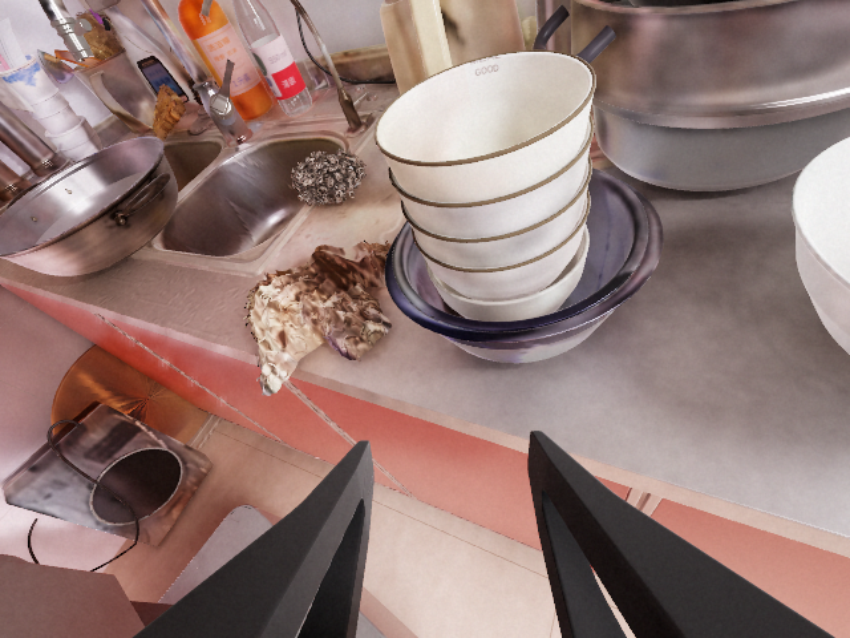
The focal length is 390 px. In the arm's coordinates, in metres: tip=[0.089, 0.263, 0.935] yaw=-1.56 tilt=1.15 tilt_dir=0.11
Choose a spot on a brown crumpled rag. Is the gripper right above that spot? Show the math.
Brown crumpled rag: at (280, 335)
Going straight down, the gripper lands at: (552, 612)
Gap right in the picture ≈ -0.180 m
Gap up in the picture ≈ 0.173 m
Picture right, in the arm's axes = (cos(yaw), sin(yaw)) = (cos(-1.56), sin(-1.56)) = (0.011, -1.000)
Picture up, in the arm's axes = (-sin(yaw), cos(yaw)) = (1.000, 0.011)
Move = gap right * picture right + gap up * picture up = -0.180 * (0.011, -1.000) + 0.173 * (1.000, 0.011) = (0.171, 0.182) m
New position = tip + move = (0.089, 0.263) + (0.171, 0.182) = (0.260, 0.445) m
Distance to move = sqrt(0.171^2 + 0.182^2) = 0.250 m
Lined up (within 0.02 m)? 0.250 >= 0.02, so no
